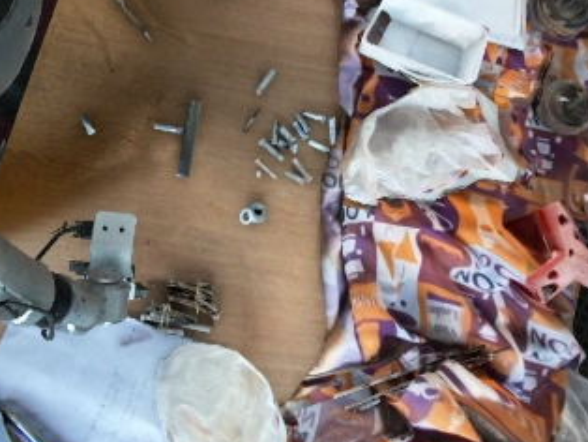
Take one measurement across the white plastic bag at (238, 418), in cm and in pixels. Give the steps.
Actual size ≈ 15.6 cm
Opposite edges: (161, 418), (282, 418)
Apparent size = 282 − 161 = 121 px
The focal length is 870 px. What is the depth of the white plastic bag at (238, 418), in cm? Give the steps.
Distance from the camera = focal length × actual size ÷ apparent size = 870 × 15.6 ÷ 121 = 112.2 cm
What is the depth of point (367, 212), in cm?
129.3
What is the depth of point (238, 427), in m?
1.129
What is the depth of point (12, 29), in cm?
94.4
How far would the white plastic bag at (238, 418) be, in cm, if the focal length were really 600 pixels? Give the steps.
Distance from the camera = focal length × actual size ÷ apparent size = 600 × 15.6 ÷ 121 = 77.4 cm
